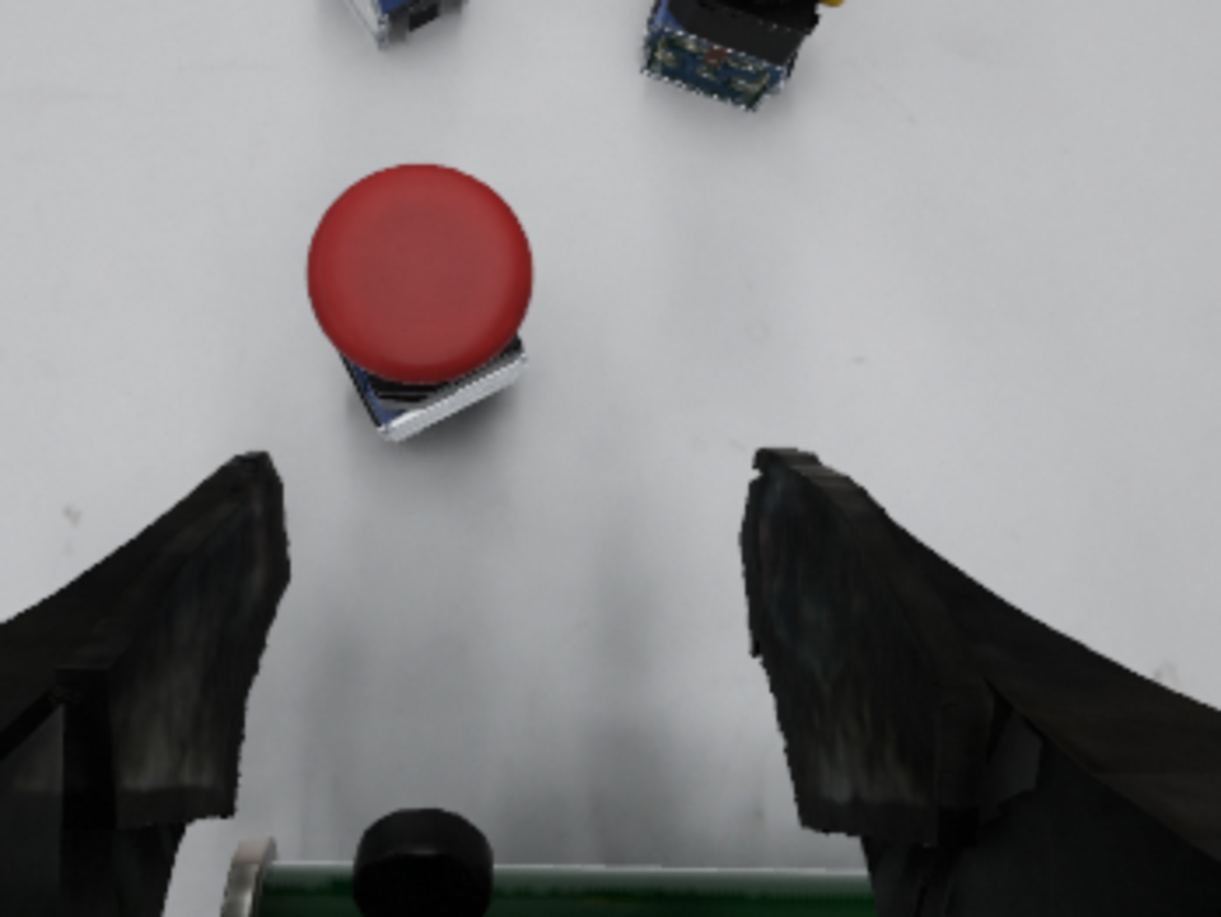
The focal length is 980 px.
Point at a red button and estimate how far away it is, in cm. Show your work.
Location: (407, 285)
Endpoints: (326, 339), (524, 233)
Apparent size = √((524 - 326)² + (339 - 233)²) = 225 px
True size ≈ 3.6 cm
Depth = focal length · true size / apparent size = 980 · 3.6 / 225 = 15.7 cm
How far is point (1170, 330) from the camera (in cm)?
24.2
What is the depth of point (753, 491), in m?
0.109
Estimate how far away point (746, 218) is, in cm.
24.2
